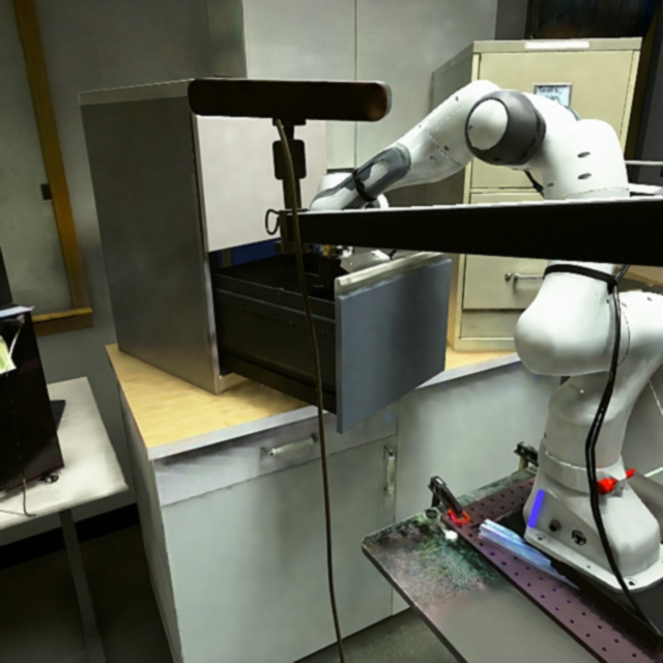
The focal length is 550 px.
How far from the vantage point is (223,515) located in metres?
1.239

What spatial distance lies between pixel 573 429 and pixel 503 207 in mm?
626

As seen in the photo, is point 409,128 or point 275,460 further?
point 409,128

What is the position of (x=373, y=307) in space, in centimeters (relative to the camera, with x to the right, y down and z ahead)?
(7.8, -4.5, 101.7)

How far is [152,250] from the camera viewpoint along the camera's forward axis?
129.7 cm

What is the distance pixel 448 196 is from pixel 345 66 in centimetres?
56.1

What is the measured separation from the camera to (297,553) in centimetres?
138.1

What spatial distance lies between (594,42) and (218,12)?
111.4cm

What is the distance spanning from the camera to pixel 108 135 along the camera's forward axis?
1291 millimetres

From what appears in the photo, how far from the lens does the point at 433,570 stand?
2.872ft

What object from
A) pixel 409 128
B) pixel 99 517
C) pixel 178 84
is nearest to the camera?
pixel 178 84

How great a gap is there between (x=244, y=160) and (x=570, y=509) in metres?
0.906

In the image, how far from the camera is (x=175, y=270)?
4.120ft

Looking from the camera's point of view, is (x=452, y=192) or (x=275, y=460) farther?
(x=452, y=192)

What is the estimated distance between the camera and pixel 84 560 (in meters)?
2.007

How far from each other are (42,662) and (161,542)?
74.3 cm

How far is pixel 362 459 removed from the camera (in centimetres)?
138.9

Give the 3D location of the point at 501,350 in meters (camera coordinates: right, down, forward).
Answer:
(0.472, 0.053, 1.514)

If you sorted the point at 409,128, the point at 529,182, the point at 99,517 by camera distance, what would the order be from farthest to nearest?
the point at 99,517
the point at 409,128
the point at 529,182

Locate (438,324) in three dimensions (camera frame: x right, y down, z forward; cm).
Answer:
(24.0, -1.5, 122.5)

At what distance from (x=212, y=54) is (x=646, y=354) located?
1648mm

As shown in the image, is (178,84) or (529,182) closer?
(178,84)

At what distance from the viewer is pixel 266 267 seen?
138.3 cm
